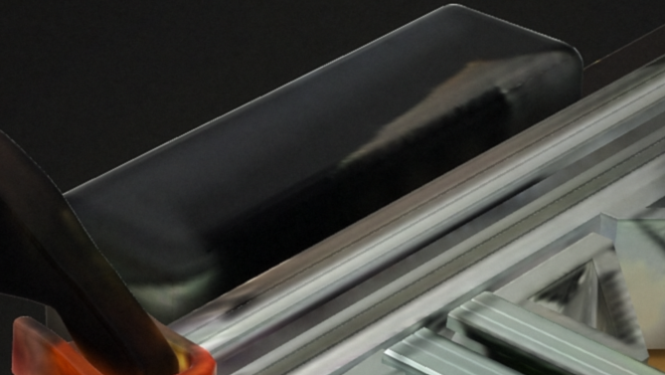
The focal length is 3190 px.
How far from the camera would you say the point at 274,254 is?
2.371 feet

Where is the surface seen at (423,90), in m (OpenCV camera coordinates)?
(0.022, -0.024, 0.779)

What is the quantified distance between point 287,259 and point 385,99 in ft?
0.207

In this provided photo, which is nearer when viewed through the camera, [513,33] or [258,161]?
[258,161]

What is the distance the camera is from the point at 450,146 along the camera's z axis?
768 mm

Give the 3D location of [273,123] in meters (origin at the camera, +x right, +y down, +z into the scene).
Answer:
(-0.014, -0.015, 0.758)

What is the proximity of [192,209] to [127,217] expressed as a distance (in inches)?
0.59

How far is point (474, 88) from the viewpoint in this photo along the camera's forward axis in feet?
2.563

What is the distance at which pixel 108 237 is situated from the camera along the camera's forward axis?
0.710 metres

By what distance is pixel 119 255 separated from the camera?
2.325 feet

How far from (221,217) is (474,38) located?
11.8 cm

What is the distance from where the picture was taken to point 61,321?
730mm

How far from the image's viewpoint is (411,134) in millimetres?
758

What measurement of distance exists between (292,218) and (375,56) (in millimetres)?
82

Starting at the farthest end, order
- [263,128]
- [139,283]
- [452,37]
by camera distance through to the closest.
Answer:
[452,37], [263,128], [139,283]

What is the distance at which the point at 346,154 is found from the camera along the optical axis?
0.746m

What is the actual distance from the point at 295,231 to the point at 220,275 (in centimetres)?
2.6

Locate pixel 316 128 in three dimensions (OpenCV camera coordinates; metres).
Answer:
(-0.004, -0.014, 0.757)

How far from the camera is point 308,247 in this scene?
732 millimetres

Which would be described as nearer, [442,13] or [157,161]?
[157,161]

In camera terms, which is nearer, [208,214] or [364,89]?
[208,214]

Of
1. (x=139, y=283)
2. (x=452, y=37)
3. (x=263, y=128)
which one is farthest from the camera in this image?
(x=452, y=37)

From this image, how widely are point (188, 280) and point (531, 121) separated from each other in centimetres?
12.9
